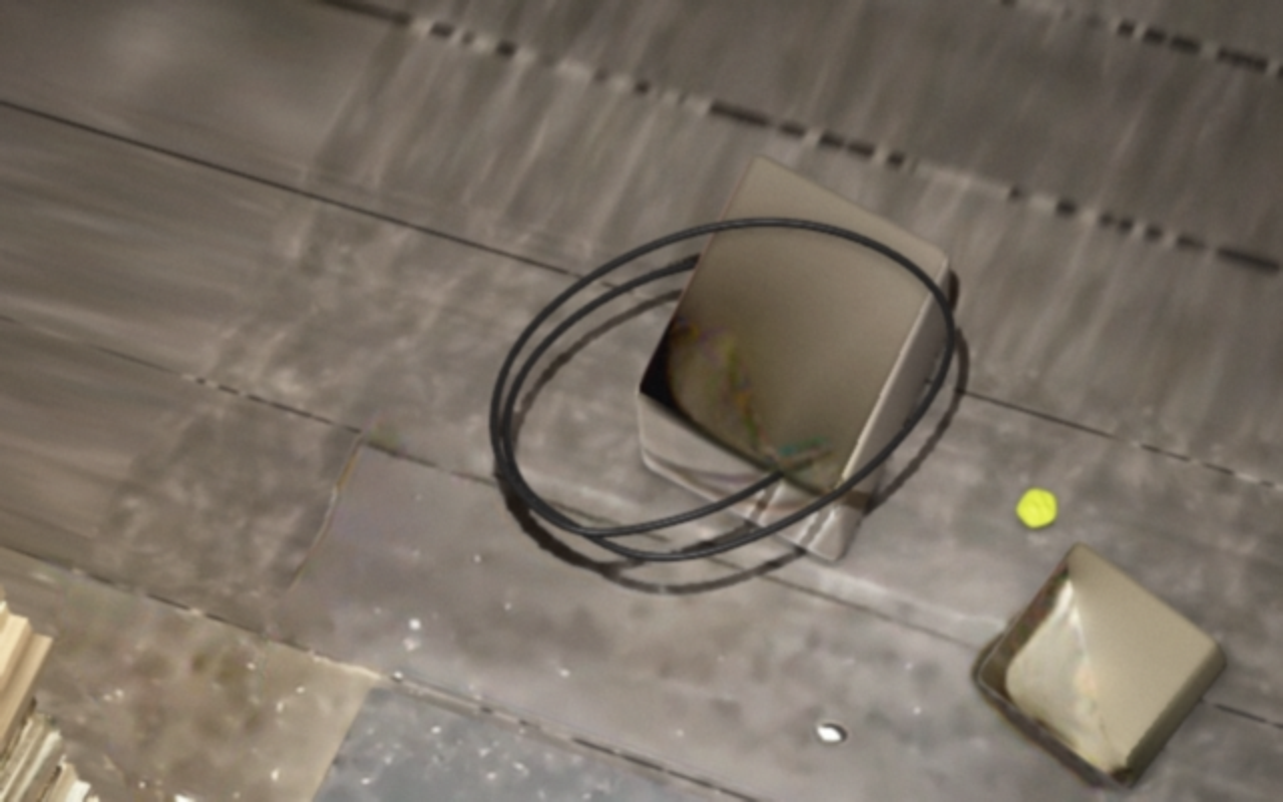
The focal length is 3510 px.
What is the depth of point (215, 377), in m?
2.491
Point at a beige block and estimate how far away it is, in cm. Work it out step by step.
Position in the image: (1071, 664)
Endpoints: (1026, 606), (1182, 723)
Apparent size = sqrt((1182 - 1026)^2 + (723 - 606)^2) = 195 px
Real size: about 12.7 cm
Distance = focal length * real size / apparent size = 3510 * 12.7 / 195 = 228.6 cm
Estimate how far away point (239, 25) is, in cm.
268.6
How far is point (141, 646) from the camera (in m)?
2.363
